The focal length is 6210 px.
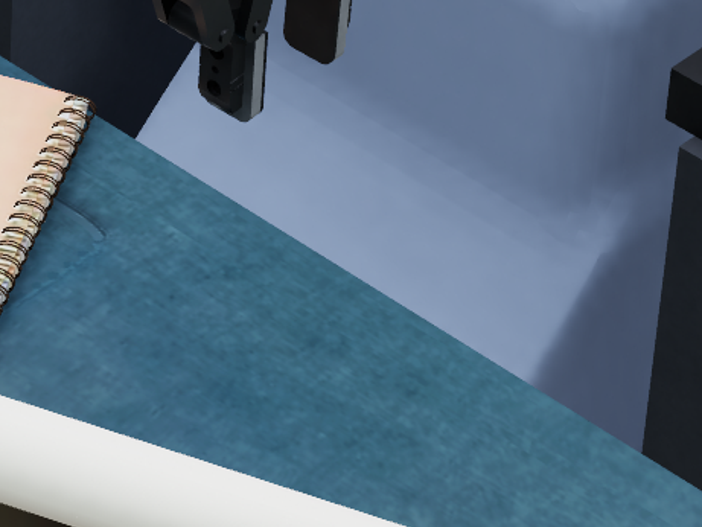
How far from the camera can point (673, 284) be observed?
2491 mm

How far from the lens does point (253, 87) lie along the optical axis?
209.3 cm

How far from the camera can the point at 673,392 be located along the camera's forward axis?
252.1cm

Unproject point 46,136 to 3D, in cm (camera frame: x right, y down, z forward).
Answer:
(-11.8, -4.9, 241.3)

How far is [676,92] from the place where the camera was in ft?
8.047

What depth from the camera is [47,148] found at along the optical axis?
2.404 meters

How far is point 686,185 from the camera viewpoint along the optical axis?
8.067 feet

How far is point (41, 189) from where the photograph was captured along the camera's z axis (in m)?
2.383

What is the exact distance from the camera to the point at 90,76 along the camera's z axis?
2.780 m

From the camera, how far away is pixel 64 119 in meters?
2.422

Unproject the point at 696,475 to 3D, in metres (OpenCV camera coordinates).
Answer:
(0.141, 0.086, 2.535)
